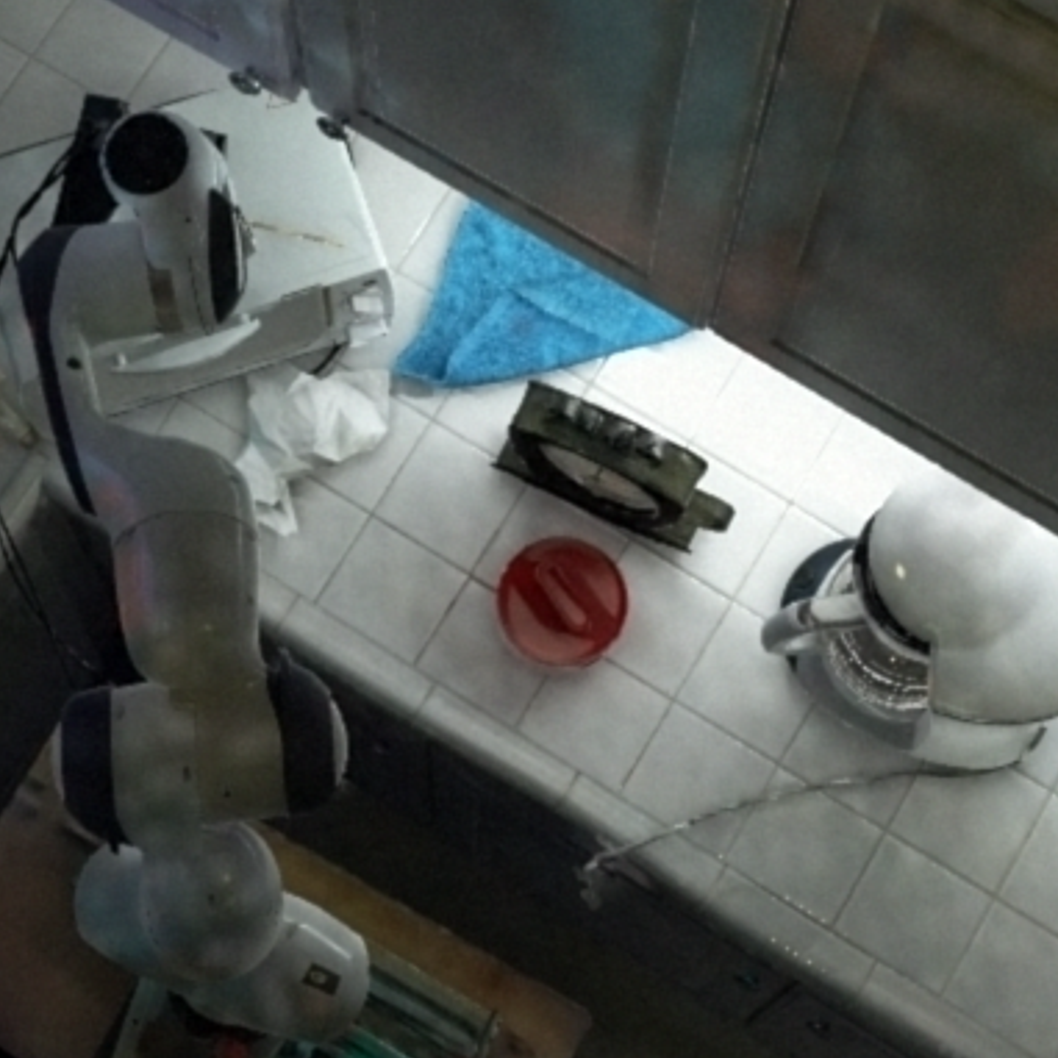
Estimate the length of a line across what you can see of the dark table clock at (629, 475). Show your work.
Real size ≈ 21.9 cm
Edge pixels: (511, 420), (730, 522)
Size in pixels = √((730 − 511)² + (522 − 420)²) = 242 px
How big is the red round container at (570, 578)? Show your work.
Real size ≈ 12.7 cm
Edge pixels: (560, 535), (560, 674)
Size in pixels = 674 − 535 = 139 px
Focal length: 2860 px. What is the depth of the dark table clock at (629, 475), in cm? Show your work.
Depth = focal length × real size / size in pixels = 2860 × 21.9 / 242 = 258.8 cm
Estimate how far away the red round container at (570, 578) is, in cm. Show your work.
Depth = focal length × real size / size in pixels = 2860 × 12.7 / 139 = 261.3 cm
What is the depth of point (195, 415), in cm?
279.9
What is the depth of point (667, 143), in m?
1.997
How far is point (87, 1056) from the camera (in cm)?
272.5
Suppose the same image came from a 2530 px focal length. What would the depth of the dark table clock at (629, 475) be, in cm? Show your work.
Depth = focal length × real size / size in pixels = 2530 × 21.9 / 242 = 229.0 cm
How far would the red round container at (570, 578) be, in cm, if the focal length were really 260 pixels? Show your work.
Depth = focal length × real size / size in pixels = 260 × 12.7 / 139 = 23.8 cm
